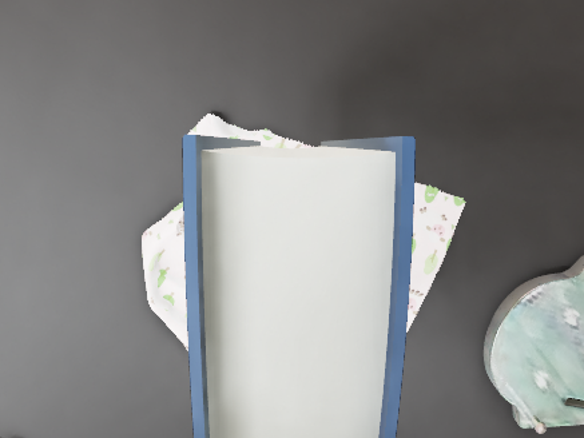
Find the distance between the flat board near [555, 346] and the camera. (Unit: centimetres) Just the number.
46.3
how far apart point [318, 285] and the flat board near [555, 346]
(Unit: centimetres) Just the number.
45.6
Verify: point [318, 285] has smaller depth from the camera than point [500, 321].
Yes.
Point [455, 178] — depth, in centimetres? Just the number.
45.5
